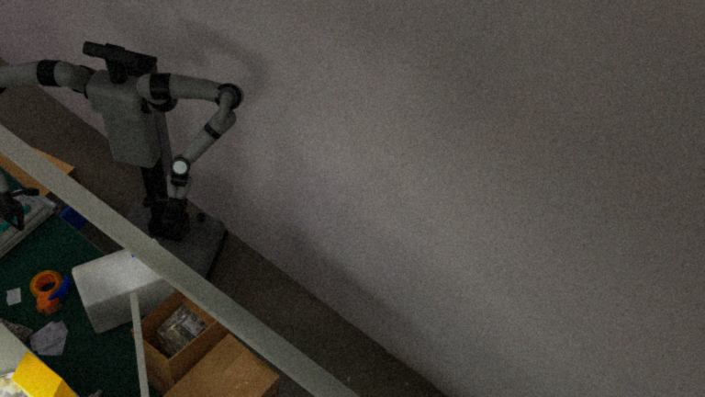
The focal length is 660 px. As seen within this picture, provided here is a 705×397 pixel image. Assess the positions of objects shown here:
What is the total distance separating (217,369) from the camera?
6.549 feet

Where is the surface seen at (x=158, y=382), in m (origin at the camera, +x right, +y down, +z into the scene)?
(-0.610, 0.578, 2.083)

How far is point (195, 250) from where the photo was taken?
10.255ft

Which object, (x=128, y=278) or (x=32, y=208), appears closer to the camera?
(x=128, y=278)

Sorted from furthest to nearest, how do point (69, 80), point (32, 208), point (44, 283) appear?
point (32, 208), point (44, 283), point (69, 80)

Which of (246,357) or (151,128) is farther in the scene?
(151,128)

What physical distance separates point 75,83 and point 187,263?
1114 mm

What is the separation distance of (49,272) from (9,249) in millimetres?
204

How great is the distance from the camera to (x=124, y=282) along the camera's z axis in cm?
217.1

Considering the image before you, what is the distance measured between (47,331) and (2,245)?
1.297ft

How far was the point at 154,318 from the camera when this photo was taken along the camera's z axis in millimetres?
2029

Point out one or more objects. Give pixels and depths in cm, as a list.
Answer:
- orange tape dispenser (47, 304): 224.7 cm
- yellow carton (39, 374): 143.5 cm
- light grey paper (51, 339): 222.5 cm

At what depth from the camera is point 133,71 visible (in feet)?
7.715

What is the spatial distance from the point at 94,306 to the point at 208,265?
101.0cm

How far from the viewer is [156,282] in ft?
7.222

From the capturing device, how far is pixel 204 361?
2.008m

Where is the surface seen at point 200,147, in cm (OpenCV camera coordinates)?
(-50.4, -16.9, 219.7)

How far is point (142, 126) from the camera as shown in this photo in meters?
2.371
